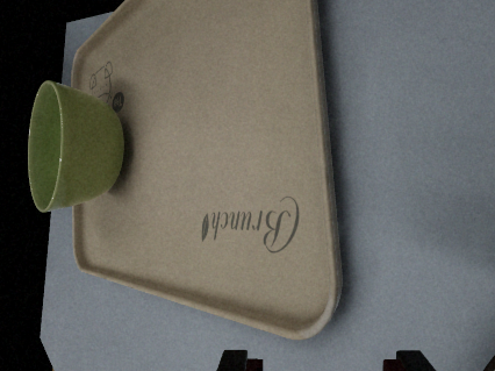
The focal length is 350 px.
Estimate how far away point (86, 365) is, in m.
0.413
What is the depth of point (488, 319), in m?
0.128
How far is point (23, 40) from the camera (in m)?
1.079
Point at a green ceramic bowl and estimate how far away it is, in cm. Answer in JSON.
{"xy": [71, 129], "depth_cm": 28.6}
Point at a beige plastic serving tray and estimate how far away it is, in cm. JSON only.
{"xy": [184, 105], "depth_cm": 27.4}
